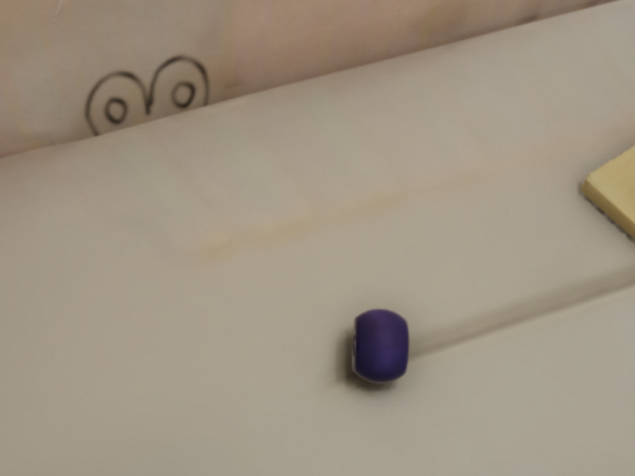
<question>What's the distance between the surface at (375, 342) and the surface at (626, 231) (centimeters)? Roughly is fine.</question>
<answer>Estimated: 14 cm.</answer>
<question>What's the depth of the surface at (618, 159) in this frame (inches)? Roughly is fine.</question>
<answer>14 in.</answer>
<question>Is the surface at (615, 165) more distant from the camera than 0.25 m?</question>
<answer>yep</answer>
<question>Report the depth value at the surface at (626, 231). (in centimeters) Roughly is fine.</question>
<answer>33 cm, roughly.</answer>
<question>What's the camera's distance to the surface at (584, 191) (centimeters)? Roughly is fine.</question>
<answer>Looks like 34 cm.</answer>
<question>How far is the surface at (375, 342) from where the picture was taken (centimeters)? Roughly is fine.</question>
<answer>Its depth is about 27 cm.</answer>
